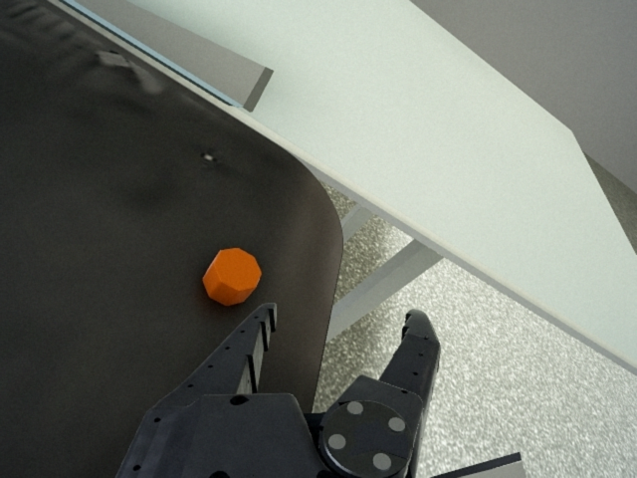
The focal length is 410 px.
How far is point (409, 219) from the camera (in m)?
0.424
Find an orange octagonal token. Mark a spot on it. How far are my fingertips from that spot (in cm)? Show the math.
Where the fingertips would meet: pixel (308, 307), depth ≈ 17.1 cm
Orange octagonal token: pixel (223, 278), depth ≈ 23.8 cm
Ahead = object depth - fingertip depth = 23.8 - 17.1 = 6.7 cm
Right of the fingertips ≈ -5.2 cm
Down from the fingertips ≈ -0.6 cm
Straight-line distance = √(ahead² + right² + down²) = √(6.7² + (-5.2)² + (-0.6)²) = 8.5 cm
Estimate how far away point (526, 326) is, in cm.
183.8
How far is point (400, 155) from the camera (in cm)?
49.3
